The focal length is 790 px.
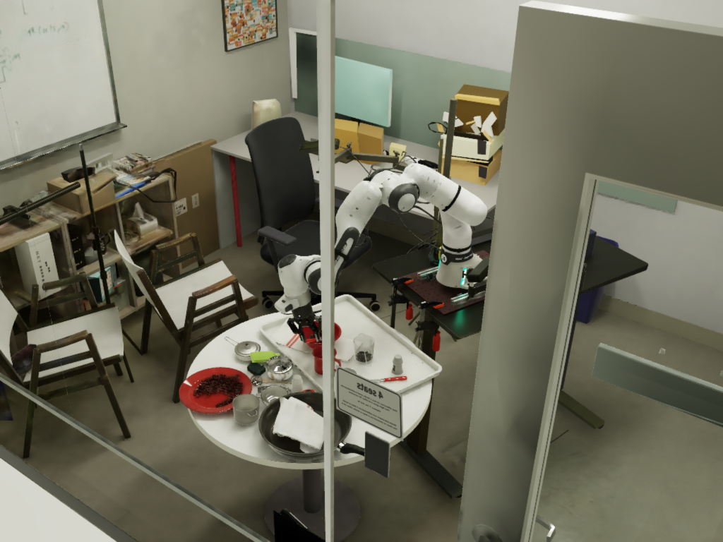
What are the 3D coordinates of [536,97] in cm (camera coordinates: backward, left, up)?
(-141.4, -31.5, 31.3)

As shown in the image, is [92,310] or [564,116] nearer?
[564,116]

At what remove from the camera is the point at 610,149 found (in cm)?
137.6

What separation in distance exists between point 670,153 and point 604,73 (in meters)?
0.17

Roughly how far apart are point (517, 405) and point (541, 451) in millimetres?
123

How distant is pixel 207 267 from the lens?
417.8cm

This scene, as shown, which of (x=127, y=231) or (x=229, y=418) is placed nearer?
(x=229, y=418)

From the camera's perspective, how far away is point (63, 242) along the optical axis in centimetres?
382.6

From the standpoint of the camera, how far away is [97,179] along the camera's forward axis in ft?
12.57

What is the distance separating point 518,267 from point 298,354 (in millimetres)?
1598

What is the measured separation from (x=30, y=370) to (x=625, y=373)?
288.0 centimetres

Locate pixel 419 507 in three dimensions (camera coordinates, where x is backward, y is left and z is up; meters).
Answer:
(-3.343, -0.245, -1.006)

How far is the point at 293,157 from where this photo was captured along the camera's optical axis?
4348 mm

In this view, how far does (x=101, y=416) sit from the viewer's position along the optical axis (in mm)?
3808

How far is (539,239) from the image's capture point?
5.026ft

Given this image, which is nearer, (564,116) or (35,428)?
(564,116)

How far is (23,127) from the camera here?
3837 mm
